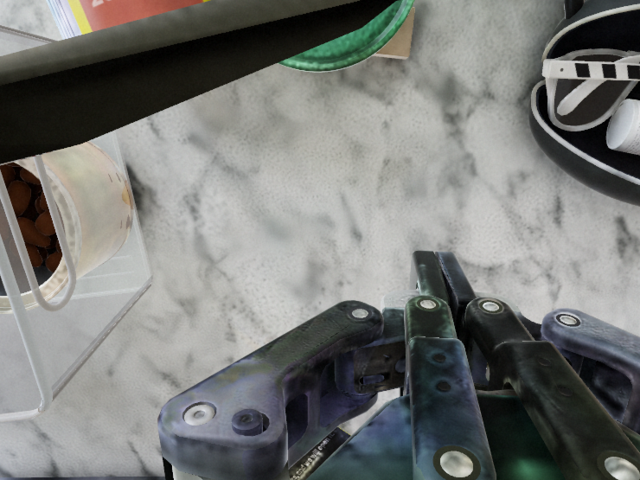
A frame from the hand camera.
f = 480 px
Query: between the point at 595,26 and the point at 142,434 which is further from camera
Result: Out of the point at 595,26 and the point at 142,434, the one further from the camera is the point at 142,434.
Query: Tell me how far into the scene the point at 179,105 sits, measured from the camera. (in metres) No need to be exact.
Result: The distance from the camera to the point at 179,105 comes out to 0.28 m.
Query: Which of the point at 104,35 and the point at 436,99 is at the greater distance from the camera?
Result: Checking the point at 104,35 against the point at 436,99, the farther from the camera turns out to be the point at 436,99.
Query: How far off is the point at 235,133 from whoever took this picture (metres)? No need to be exact.
Result: Seen from the camera, the point at 235,133 lies at a depth of 0.29 m.
